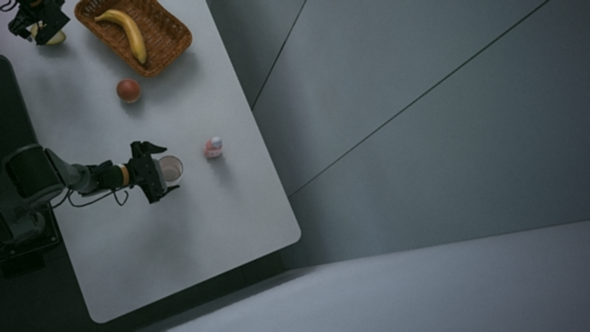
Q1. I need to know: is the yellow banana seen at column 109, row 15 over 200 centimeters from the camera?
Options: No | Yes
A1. No

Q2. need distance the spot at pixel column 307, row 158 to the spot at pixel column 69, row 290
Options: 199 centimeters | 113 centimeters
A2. 113 centimeters

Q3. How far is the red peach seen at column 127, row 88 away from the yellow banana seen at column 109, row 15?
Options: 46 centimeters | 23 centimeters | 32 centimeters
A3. 23 centimeters

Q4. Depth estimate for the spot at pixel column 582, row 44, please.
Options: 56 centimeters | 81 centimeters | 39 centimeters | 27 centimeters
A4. 56 centimeters

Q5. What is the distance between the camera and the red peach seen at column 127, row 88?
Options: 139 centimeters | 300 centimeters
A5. 139 centimeters

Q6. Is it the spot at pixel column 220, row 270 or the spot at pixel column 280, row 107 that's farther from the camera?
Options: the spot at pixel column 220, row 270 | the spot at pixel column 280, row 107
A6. the spot at pixel column 280, row 107

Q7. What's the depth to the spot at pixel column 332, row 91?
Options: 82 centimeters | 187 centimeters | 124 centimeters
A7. 124 centimeters

